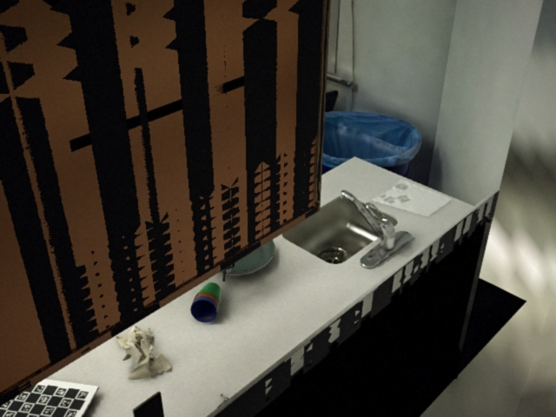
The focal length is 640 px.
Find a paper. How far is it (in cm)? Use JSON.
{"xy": [422, 201], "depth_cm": 237.8}
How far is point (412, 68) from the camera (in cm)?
301.1
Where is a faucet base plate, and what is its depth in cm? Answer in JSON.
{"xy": [377, 254], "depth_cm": 208.2}
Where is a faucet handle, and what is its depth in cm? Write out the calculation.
Position in the image: (387, 233)
Endpoints: (373, 204), (391, 238)
Apparent span = √((391 - 373)² + (238 - 204)²) = 38 px
Real span ≈ 12.9 cm
Depth = focal length × real span / apparent span = 640 × 12.9 / 38 = 217.3 cm
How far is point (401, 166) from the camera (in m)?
2.85
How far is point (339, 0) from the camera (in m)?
3.14
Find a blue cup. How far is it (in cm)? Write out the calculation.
Position in the image: (200, 308)
Endpoints: (191, 306), (217, 312)
Apparent span = √((217 - 191)² + (312 - 306)²) = 27 px
Real span ≈ 7.7 cm
Depth = focal length × real span / apparent span = 640 × 7.7 / 27 = 182.5 cm
